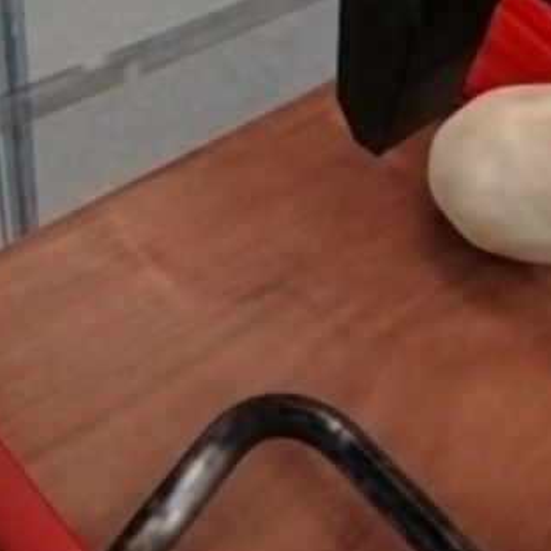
Query: The point at 288,131 and the point at 260,454: which is further from the camera?
Result: the point at 288,131
Query: The point at 0,484 and the point at 99,521: which is further from the camera?
Result: the point at 99,521
Query: The point at 288,400 and the point at 9,327: which is further from the camera?
Result: the point at 9,327
Query: What's the distance to the point at 75,392 from the camera position, in cm?
Result: 21.9 cm
Query: What is the true 3D distance from the point at 288,400 to the point at 9,327, in cm?
Result: 8.2 cm
